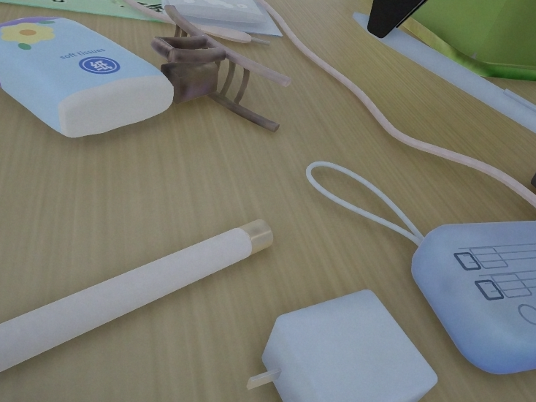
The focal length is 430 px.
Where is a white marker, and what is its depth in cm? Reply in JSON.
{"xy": [63, 321], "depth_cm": 13.9}
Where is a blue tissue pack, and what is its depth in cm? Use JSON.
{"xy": [100, 95], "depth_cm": 21.2}
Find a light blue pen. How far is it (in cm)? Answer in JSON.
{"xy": [416, 48], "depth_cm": 23.7}
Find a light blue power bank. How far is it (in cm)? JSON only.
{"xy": [526, 270], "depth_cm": 18.1}
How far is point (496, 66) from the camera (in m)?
0.430
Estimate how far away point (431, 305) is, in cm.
18.8
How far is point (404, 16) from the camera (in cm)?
22.4
